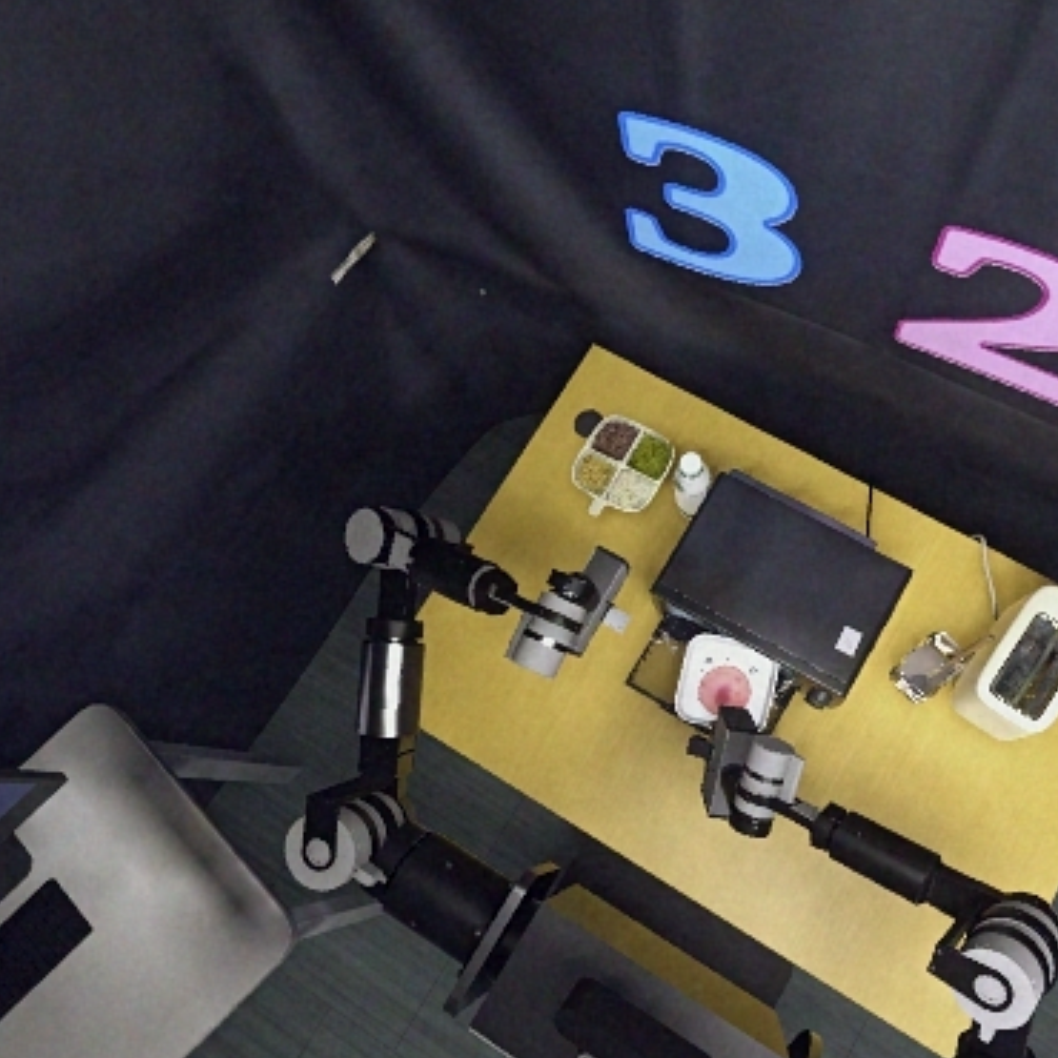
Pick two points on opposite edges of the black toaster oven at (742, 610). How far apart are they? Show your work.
True size ≈ 34.2 cm
Edges: (663, 567), (857, 674)
Size in the image = √((857 − 663)² + (674 − 567)²) = 222 px
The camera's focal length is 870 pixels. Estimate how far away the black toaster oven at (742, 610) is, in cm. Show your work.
Depth = focal length × true size / size in the image = 870 × 34.2 / 222 = 134.0 cm
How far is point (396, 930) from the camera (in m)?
2.222
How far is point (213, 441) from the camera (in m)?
1.639
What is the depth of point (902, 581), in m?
1.348
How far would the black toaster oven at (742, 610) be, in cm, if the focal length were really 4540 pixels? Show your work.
Depth = focal length × true size / size in the image = 4540 × 34.2 / 222 = 699.4 cm
